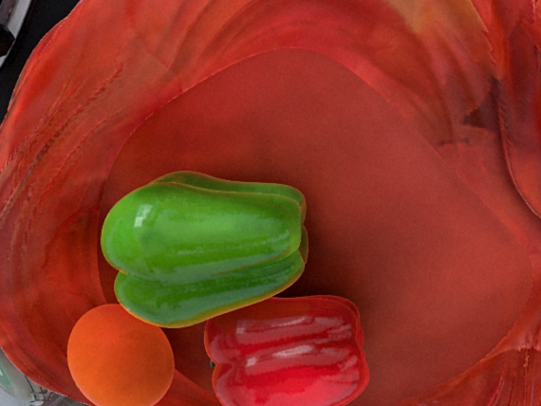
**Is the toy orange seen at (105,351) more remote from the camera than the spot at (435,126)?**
Yes

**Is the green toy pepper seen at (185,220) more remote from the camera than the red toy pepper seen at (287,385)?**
No

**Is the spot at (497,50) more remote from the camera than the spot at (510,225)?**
No

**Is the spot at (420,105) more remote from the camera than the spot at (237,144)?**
No

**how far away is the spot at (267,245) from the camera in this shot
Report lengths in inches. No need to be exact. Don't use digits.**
Five inches

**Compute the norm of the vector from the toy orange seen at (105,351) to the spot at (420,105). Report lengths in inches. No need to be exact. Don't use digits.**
Eight inches

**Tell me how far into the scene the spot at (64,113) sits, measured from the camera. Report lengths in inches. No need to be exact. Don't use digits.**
Five inches

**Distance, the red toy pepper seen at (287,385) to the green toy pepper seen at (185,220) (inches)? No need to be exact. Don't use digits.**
Three inches

